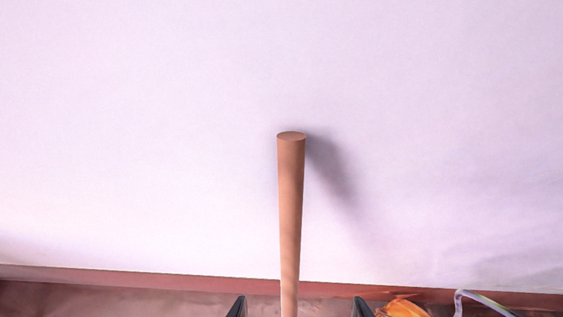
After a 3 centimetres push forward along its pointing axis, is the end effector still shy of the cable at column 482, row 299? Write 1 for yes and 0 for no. 1
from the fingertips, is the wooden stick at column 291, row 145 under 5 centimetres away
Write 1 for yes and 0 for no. 0
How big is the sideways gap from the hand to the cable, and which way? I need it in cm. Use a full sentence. The off-center distance of the cable from the gripper centerline is 18.3 centimetres to the right.
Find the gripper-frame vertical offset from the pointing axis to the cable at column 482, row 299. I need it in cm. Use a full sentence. The gripper's vertical error to the cable at column 482, row 299, expressed in its own frame, is 8.9 centimetres down.
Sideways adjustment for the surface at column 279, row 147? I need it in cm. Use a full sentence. I need to move sideways to line up with the surface at column 279, row 147, and the move is 1.1 centimetres to the left.
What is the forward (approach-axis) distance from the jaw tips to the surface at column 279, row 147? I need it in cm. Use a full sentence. Along the gripper's pointing direction, the surface at column 279, row 147 lies ahead of the fingertips by 4.9 centimetres.
